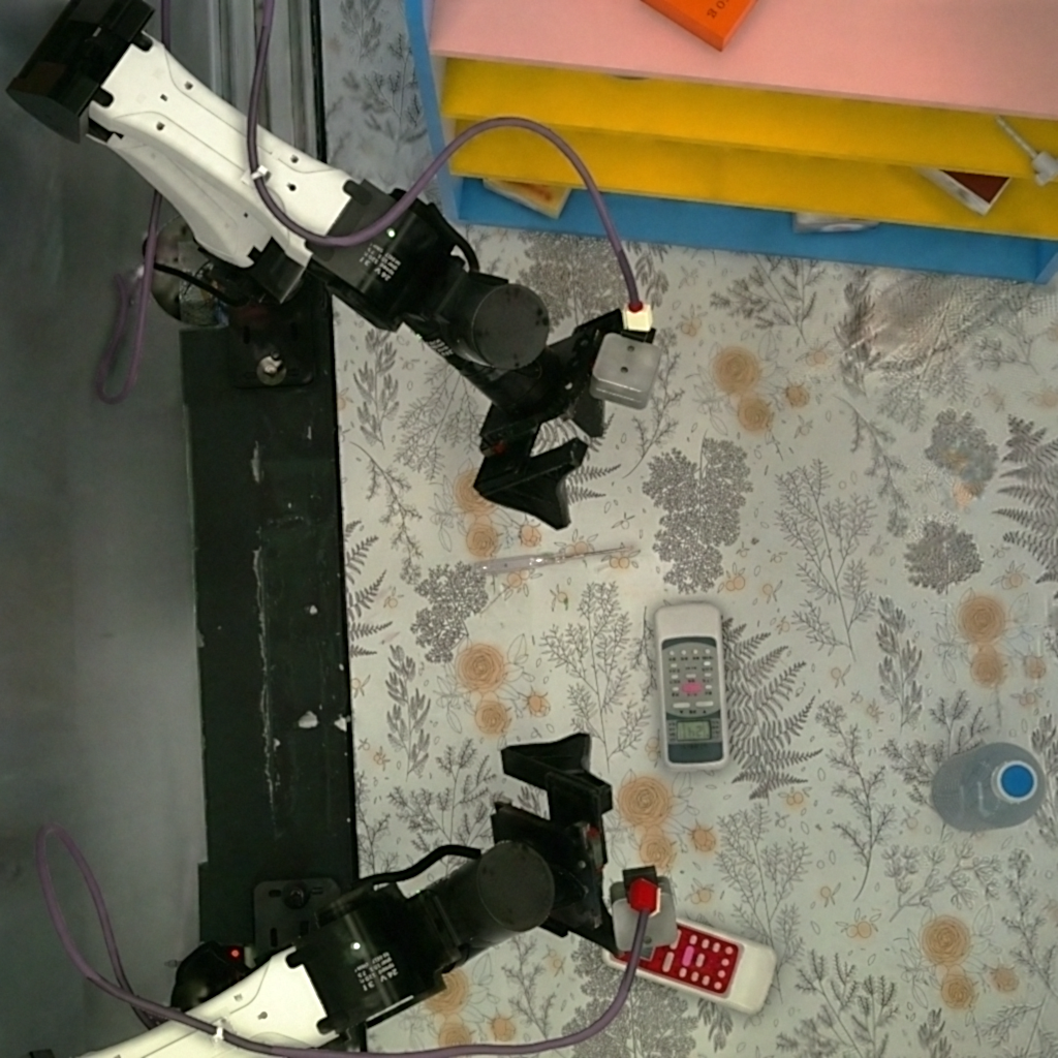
- the white remote control at (705, 739) physical width: 0.06 meters
- the white remote control at (705, 739) end-to-end length: 0.14 meters
- estimated depth of the translucent screwdriver: 1.89 meters
- the white remote control at (705, 739) depth estimate: 1.87 meters
